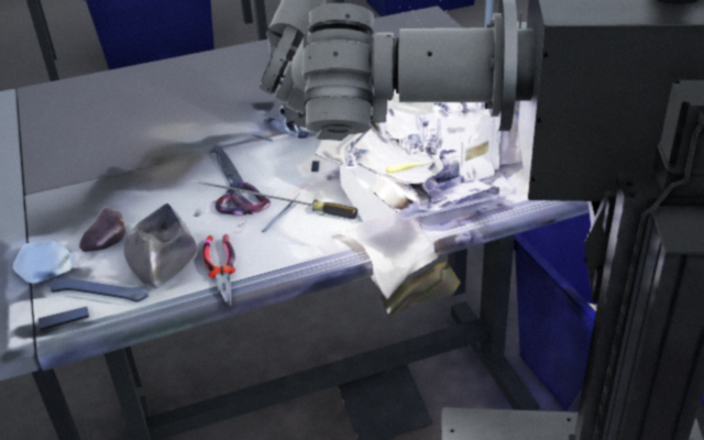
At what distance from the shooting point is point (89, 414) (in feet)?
7.590

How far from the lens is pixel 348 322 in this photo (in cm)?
255.1

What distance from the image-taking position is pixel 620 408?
1051 millimetres

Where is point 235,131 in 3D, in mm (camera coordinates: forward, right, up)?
(2031, -283, 216)

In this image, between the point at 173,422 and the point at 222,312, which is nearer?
the point at 222,312

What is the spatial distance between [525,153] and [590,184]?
0.102m

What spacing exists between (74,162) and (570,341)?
50.18 inches

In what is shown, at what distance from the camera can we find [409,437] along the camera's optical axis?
2.198 m

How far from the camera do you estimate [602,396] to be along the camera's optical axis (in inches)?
43.18

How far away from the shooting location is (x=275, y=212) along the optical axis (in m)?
1.756

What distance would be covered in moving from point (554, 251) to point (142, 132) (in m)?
1.122

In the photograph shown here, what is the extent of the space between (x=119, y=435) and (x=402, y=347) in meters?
0.800

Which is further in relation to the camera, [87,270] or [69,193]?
[69,193]

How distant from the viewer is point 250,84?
7.293 ft

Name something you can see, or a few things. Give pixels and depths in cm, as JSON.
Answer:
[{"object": "long screwdriver", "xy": [342, 210], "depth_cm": 171.1}, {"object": "scissors", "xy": [250, 208], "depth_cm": 174.6}, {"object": "pale blue flat slab", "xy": [43, 263], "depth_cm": 163.1}, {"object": "pliers", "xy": [219, 273], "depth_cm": 159.0}]

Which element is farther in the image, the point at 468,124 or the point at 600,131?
the point at 468,124

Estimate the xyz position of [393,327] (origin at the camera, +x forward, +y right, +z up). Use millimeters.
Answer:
(2526, 125, -325)

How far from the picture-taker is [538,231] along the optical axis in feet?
7.173
